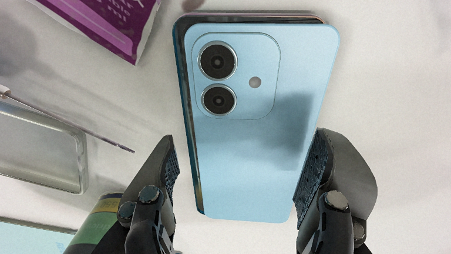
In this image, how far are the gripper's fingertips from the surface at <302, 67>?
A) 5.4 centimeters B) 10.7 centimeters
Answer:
A
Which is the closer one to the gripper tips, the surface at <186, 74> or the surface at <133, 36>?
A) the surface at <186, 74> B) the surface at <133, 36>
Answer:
A
